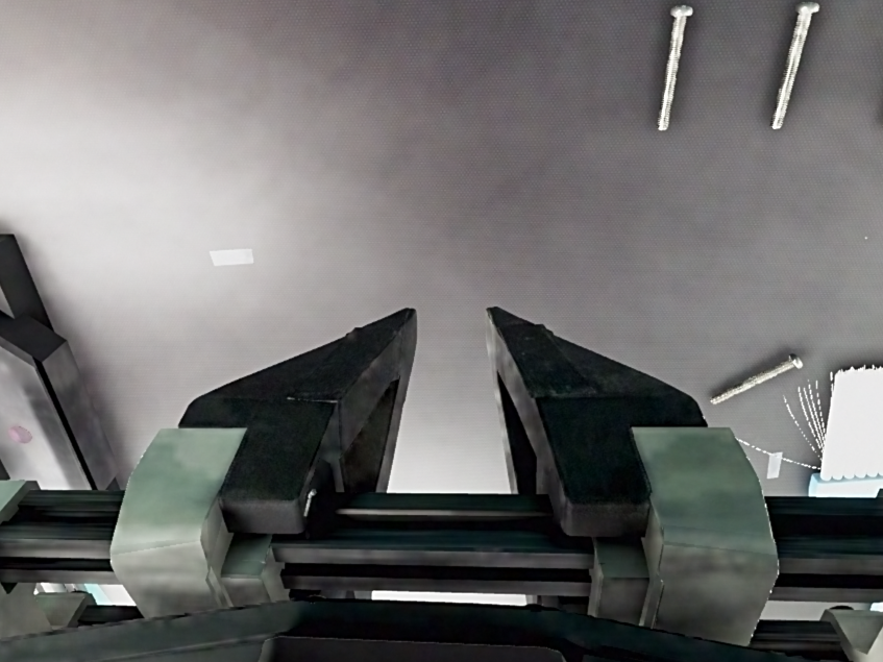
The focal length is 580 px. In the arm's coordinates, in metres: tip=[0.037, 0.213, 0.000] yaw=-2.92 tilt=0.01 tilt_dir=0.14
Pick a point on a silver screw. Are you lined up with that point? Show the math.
Silver screw: at (790, 65)
Going straight down, the gripper lands at: (456, 208)
Offset right in the image ~ 0.119 m
Offset up in the image ~ 0.053 m
Image right, in the arm's axes = (cos(yaw), sin(yaw)) = (cos(-2.92), sin(-2.92)) = (-0.976, -0.220)
Image up, in the arm's axes = (-sin(yaw), cos(yaw)) = (0.220, -0.976)
Move = offset right * image right + offset up * image up = 0.119 * (-0.976, -0.220) + 0.053 * (0.220, -0.976) = (-0.104, -0.078) m
Goal = tip + move = (0.037, 0.213) + (-0.104, -0.078) = (-0.067, 0.135) m
Length of the move = sqrt((-0.104)**2 + (-0.078)**2) = 0.130 m
Lined up (within 0.02 m)? 0.130 >= 0.02, so no
